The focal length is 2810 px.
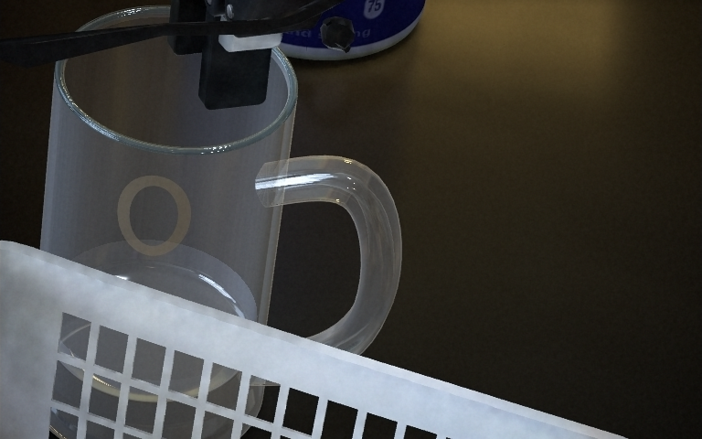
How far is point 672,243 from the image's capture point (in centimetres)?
120.1

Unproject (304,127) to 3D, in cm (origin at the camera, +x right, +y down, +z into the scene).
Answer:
(-2.0, -4.0, 123.2)

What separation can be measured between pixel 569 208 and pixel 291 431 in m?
0.284

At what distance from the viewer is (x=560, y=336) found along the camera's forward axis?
1.146 meters

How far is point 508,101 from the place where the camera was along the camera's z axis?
1.266m

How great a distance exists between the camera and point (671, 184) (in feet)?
4.047

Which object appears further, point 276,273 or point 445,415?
point 276,273

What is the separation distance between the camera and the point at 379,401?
3.103 ft

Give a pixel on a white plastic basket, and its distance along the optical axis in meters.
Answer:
(31, 365), 0.986 meters

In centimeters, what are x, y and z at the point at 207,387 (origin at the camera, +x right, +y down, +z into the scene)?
(-4.9, 5.8, 96.5)

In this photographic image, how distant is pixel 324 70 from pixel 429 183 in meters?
0.087

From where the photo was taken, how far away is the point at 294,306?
113.9 centimetres

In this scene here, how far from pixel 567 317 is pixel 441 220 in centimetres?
7.5

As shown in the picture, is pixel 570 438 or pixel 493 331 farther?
pixel 493 331

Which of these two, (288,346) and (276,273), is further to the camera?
(276,273)

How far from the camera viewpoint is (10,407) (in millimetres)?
999

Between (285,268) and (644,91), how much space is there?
0.724ft

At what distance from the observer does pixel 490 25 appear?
1310mm
